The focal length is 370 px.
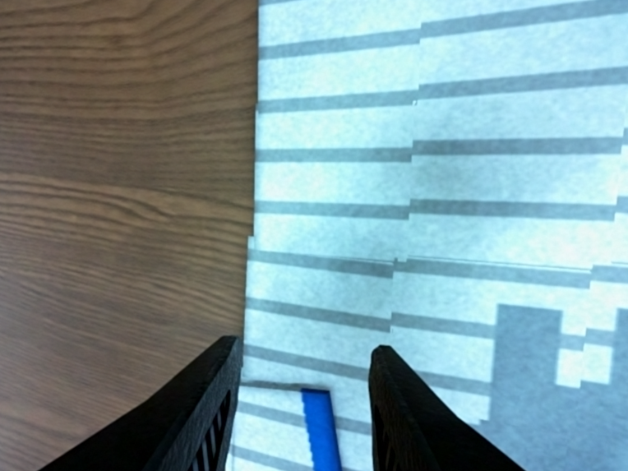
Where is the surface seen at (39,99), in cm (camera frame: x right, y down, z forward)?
(-17.5, -8.8, 25.1)

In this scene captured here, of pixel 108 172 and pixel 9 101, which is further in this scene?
pixel 9 101

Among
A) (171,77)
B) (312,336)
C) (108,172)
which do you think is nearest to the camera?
(312,336)

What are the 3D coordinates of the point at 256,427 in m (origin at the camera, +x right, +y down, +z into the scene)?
(-0.030, 0.101, 0.200)

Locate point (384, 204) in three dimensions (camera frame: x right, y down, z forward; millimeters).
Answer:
(33, -14, 171)

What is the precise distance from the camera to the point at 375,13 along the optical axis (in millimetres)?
166

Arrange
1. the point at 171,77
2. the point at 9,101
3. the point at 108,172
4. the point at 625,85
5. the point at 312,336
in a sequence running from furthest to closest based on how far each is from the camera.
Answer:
the point at 9,101 → the point at 108,172 → the point at 171,77 → the point at 312,336 → the point at 625,85

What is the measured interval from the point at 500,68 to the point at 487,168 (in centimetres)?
4.1

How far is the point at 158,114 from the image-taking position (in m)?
0.219

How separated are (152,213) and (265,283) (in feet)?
0.277

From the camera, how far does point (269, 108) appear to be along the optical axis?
18.8 cm

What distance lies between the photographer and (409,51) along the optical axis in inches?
6.37

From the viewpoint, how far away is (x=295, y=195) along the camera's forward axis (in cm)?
18.7

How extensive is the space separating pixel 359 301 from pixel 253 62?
133mm

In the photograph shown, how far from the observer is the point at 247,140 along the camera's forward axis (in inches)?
7.85

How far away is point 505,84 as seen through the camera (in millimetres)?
149

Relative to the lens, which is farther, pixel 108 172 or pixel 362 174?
pixel 108 172

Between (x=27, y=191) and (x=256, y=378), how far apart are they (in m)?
0.200

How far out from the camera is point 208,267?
214mm

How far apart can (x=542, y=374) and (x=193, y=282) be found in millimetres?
181

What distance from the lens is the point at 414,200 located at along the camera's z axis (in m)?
0.166

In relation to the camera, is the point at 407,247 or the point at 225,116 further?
the point at 225,116

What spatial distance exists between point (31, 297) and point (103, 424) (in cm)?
9.9
